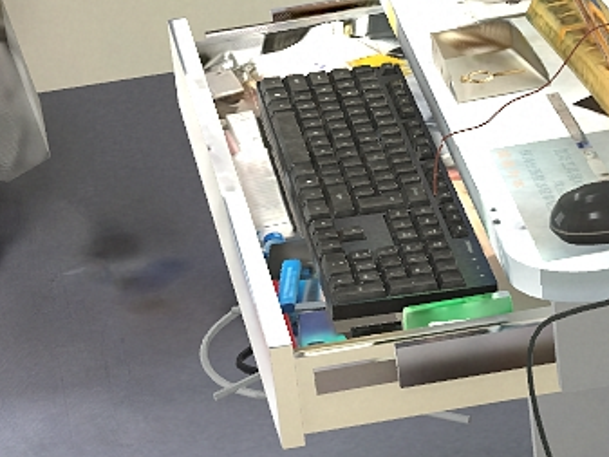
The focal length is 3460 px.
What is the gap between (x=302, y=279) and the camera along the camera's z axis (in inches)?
99.68

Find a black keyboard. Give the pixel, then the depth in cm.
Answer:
[355, 183], 261.3 cm

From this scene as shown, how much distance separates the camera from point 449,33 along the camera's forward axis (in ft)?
8.792

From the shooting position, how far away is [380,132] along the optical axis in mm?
2699

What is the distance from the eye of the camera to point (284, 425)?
2.379 m

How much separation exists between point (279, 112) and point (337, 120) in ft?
0.165

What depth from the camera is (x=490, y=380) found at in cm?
239.5

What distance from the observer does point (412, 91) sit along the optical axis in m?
2.845

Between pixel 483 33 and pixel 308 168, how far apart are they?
0.583 feet

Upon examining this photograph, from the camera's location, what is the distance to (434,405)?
7.863ft

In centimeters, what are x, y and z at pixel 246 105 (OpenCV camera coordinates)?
(-4.8, -10.2, 286.1)

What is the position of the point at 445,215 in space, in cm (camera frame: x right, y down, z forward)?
(10.4, -0.9, 255.3)

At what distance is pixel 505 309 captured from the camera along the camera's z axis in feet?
7.985

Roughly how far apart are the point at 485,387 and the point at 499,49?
389 millimetres
